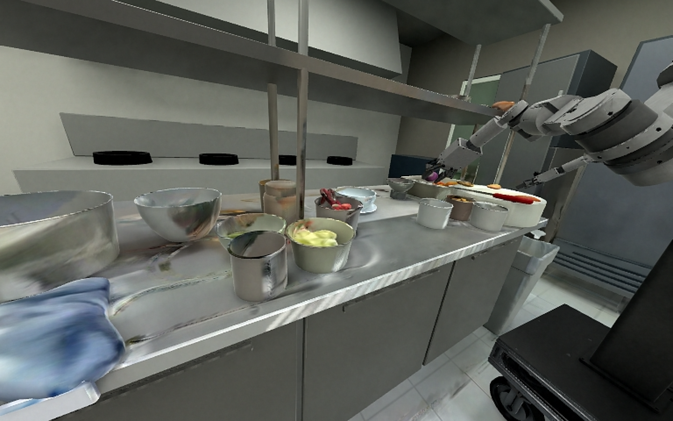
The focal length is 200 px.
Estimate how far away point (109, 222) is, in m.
0.45
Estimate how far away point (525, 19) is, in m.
0.91
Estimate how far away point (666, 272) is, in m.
0.60
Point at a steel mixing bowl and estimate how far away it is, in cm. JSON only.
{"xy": [170, 211], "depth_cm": 50.1}
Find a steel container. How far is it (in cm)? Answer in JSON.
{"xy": [250, 249], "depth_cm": 45.1}
